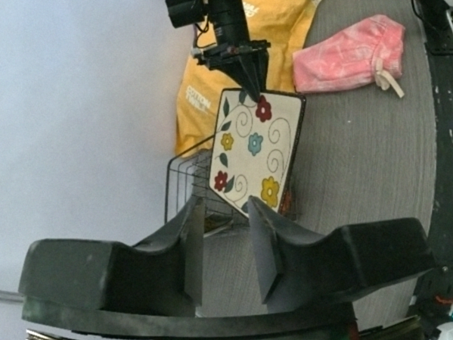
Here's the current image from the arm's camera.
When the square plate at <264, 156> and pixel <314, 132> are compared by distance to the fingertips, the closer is the square plate at <264, 156>.
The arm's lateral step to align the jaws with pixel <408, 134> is 36 cm right.
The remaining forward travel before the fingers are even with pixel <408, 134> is 19 cm.
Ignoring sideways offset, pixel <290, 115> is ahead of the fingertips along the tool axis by 18 cm.
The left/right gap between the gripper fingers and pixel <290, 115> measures 10 cm right.
